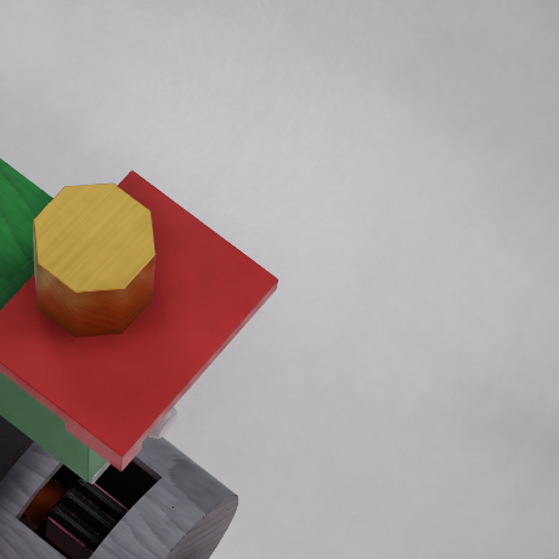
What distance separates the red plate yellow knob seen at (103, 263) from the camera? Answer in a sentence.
From where the picture was taken, the red plate yellow knob seen at (103, 263) is about 45.9 cm away.
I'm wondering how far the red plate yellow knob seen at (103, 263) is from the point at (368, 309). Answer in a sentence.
distance from the point at (368, 309) to the red plate yellow knob seen at (103, 263) is roughly 30.9 cm
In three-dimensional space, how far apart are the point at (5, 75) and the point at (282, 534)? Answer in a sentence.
Between the point at (5, 75) and the point at (282, 534), the distance is 17.4 cm.
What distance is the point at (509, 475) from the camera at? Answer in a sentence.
Judging by eye, the point at (509, 475) is 74.3 cm from the camera.
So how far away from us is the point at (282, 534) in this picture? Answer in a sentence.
Looking through the camera, the point at (282, 534) is about 73.0 cm away.
